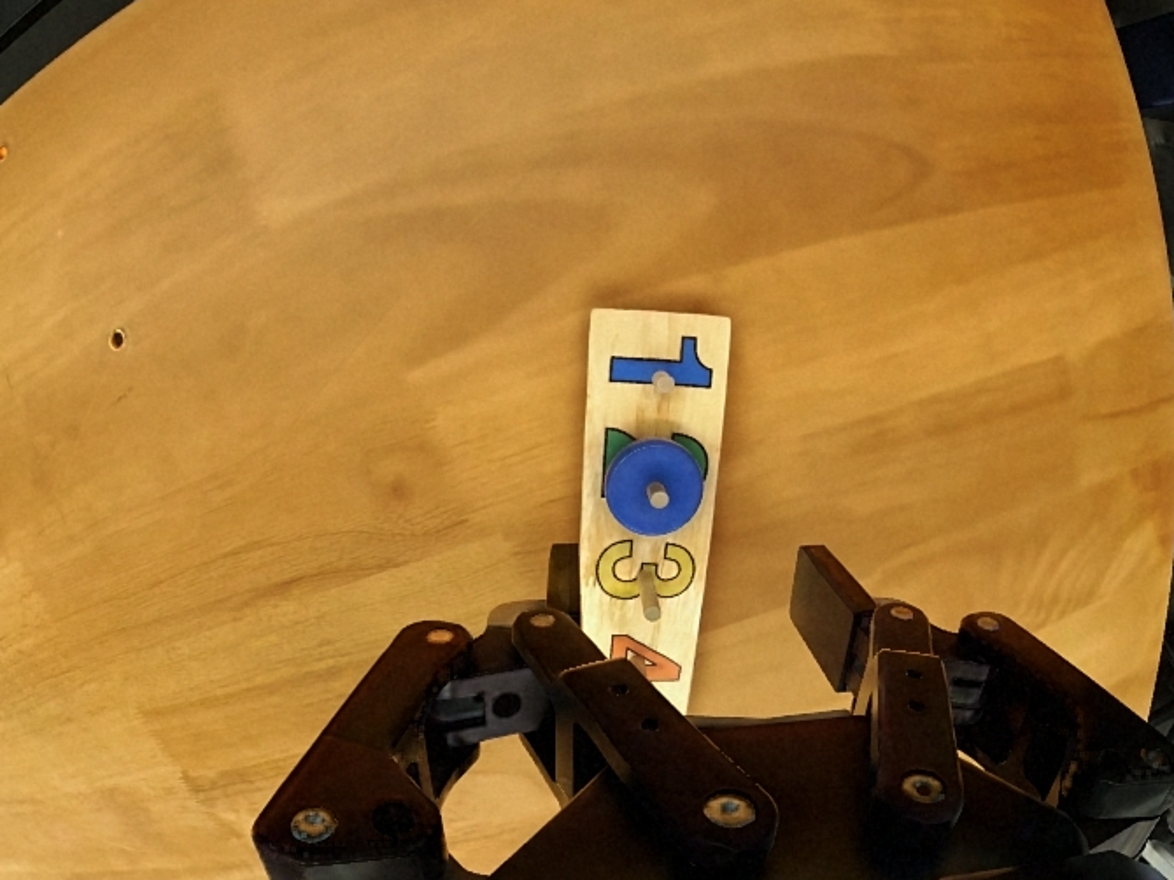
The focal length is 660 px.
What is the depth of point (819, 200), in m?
0.23
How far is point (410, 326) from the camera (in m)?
0.24
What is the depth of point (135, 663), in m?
0.29
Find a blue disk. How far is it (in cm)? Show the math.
Location: (687, 481)
Opposite edges: (618, 451), (688, 521)
Apparent size = sqrt((688 - 618)^2 + (521 - 451)^2) = 99 px
Actual size: about 3.8 cm
Depth = focal length * actual size / apparent size = 660 * 3.8 / 99 = 25.3 cm
